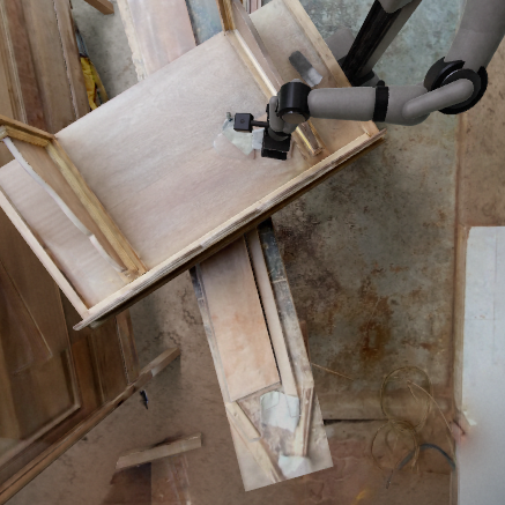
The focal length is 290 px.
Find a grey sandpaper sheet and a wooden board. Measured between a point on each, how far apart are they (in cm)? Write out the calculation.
Grey sandpaper sheet: pixel (314, 78), depth ≈ 87.8 cm
Wooden board: pixel (165, 43), depth ≈ 85.9 cm
Gap in the image plane ≈ 44.6 cm
Depth gap = 87.8 − 85.9 = 1.9 cm
Straight-line distance = √(gap in the image plane² + depth gap²) = √(44.6² + 1.9²) = 44.6 cm
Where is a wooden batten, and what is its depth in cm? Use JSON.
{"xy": [269, 304], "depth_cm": 91.0}
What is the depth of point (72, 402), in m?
1.11
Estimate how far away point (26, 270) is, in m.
1.03
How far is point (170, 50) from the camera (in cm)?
86.1
